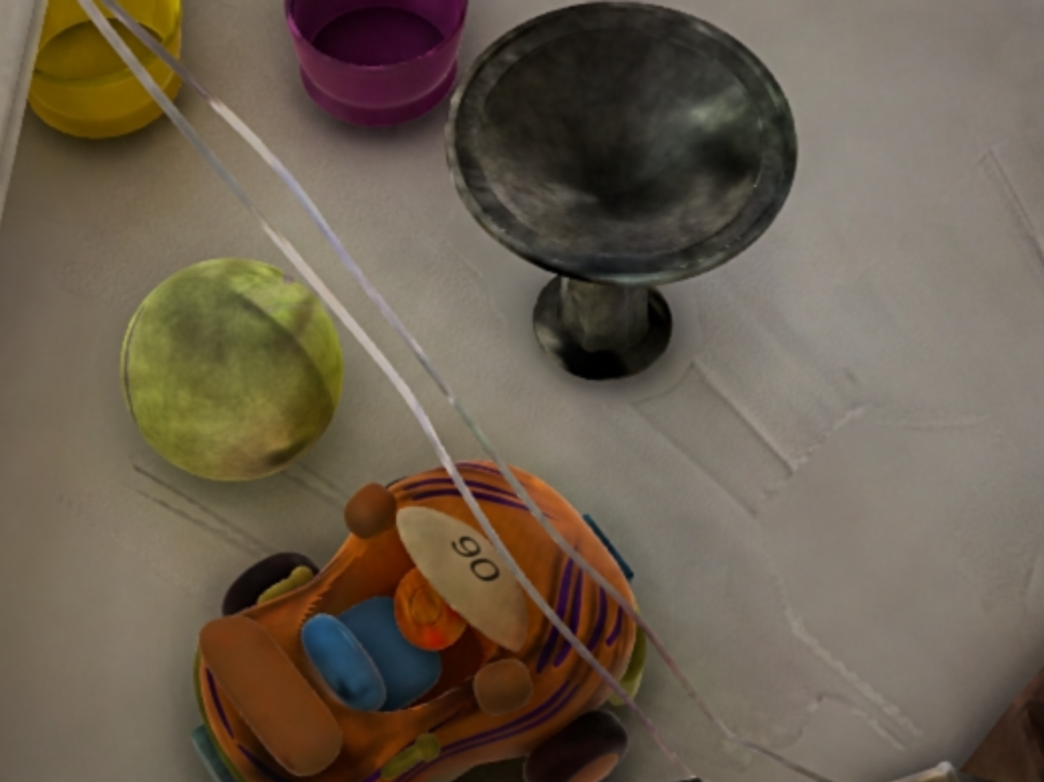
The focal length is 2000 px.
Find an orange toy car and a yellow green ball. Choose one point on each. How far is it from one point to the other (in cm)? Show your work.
Orange toy car: pixel (346, 710), depth ≈ 50.3 cm
Yellow green ball: pixel (218, 401), depth ≈ 54.5 cm
Gap in the image plane ≈ 8.7 cm
Depth gap = 54.5 − 50.3 = 4.2 cm
Distance = √(gap in the image plane² + depth gap²) = √(8.7² + 4.2²) = 9.7 cm
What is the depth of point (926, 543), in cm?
57.7
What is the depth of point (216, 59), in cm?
67.4
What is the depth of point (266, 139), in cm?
65.7
